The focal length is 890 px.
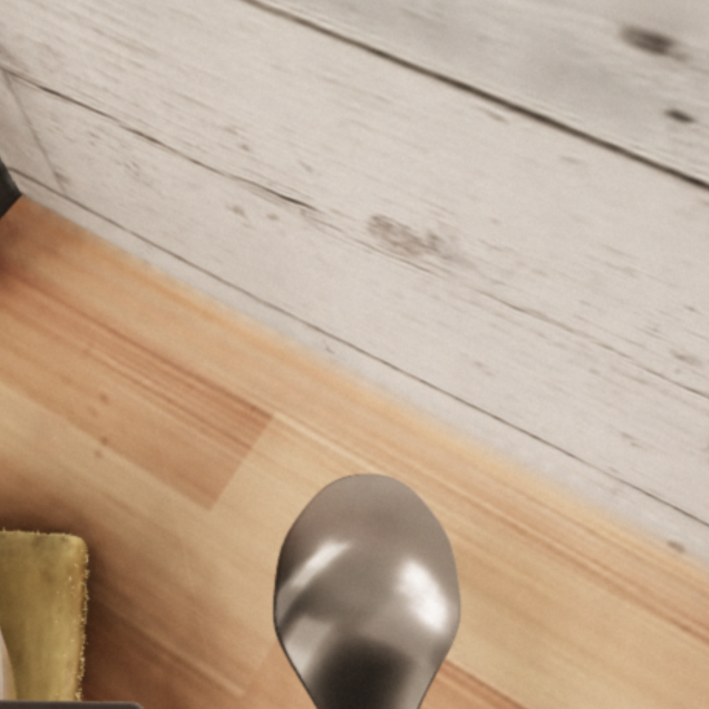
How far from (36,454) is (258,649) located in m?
0.076

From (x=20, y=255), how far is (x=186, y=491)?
89 millimetres

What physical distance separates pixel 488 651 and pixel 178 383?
10.3 cm

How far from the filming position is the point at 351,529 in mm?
161

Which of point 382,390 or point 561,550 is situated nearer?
point 561,550

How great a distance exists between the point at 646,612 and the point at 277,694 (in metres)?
0.087

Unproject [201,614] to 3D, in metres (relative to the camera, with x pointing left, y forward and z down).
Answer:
(0.036, 0.214, 0.060)

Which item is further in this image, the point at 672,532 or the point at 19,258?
the point at 19,258

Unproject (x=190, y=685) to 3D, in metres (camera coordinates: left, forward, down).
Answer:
(0.037, 0.207, 0.074)

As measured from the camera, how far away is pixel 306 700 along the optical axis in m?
0.205

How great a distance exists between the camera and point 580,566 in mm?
216

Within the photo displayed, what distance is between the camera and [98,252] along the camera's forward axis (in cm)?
26.0

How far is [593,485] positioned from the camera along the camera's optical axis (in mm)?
224

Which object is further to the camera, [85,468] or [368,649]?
[85,468]

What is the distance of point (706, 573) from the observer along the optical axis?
0.214 metres

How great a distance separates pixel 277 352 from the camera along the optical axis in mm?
244

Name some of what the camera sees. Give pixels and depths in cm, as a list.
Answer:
- spoon (332, 593): 15.3 cm

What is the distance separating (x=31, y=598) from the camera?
0.206 metres
